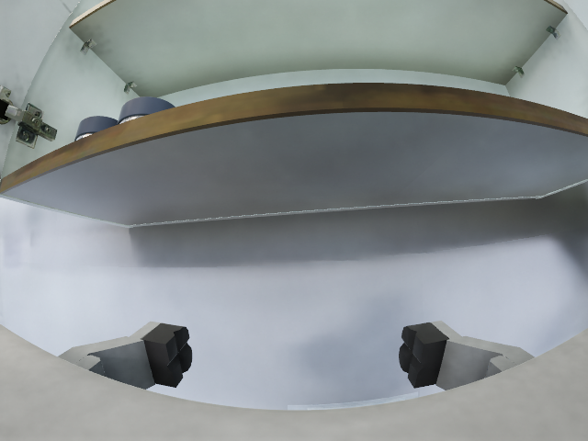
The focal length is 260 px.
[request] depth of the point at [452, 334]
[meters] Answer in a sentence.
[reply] In camera coordinates, the point at [452, 334] has a depth of 0.065 m.
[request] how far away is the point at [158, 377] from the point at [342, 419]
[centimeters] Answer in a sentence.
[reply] The real-world distance between the point at [342, 419] and the point at [158, 377] is approximately 6.7 cm.
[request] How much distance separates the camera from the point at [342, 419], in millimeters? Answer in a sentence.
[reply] In this image, the depth of the point at [342, 419] is roughly 30 mm.
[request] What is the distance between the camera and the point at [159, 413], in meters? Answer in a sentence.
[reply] The camera sees the point at [159, 413] at a depth of 0.027 m.
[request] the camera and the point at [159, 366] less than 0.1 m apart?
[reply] yes
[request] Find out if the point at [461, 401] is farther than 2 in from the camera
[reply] no
